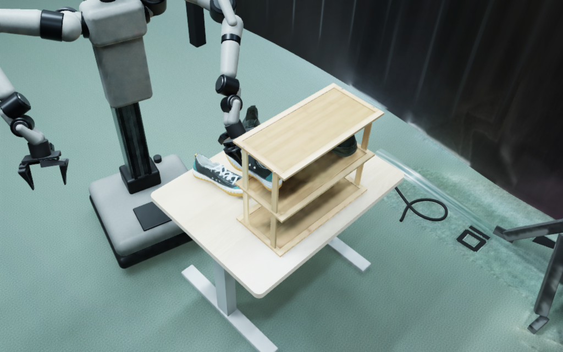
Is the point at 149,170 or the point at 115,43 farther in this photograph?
the point at 149,170

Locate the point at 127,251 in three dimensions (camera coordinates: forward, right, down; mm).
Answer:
(2236, -672, 328)

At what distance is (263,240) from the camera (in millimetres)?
1761

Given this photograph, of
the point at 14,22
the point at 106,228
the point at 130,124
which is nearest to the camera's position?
the point at 14,22

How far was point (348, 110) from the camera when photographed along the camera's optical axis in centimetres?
169.9

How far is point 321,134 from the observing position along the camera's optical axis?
1.608 meters

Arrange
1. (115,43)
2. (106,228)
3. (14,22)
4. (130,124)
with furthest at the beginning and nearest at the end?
(106,228), (130,124), (115,43), (14,22)

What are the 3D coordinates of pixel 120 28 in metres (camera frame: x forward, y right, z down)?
(1.719, -0.540, -0.494)

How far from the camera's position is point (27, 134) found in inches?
58.00

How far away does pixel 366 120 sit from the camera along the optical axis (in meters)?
1.663

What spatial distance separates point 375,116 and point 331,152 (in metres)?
0.227

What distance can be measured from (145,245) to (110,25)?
993 millimetres

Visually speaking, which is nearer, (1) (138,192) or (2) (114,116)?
(2) (114,116)

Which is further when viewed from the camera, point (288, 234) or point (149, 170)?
point (149, 170)

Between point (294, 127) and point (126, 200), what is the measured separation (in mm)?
1120

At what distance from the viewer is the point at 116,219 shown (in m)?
2.312

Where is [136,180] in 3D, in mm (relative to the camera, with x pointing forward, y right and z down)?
(2381, -677, 19)

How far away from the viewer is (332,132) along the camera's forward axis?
5.307ft

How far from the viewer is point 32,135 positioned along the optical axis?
148.2cm

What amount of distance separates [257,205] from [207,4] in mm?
720

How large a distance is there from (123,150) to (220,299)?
794 mm

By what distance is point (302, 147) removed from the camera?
1.563 meters

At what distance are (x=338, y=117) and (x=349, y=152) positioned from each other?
173 millimetres
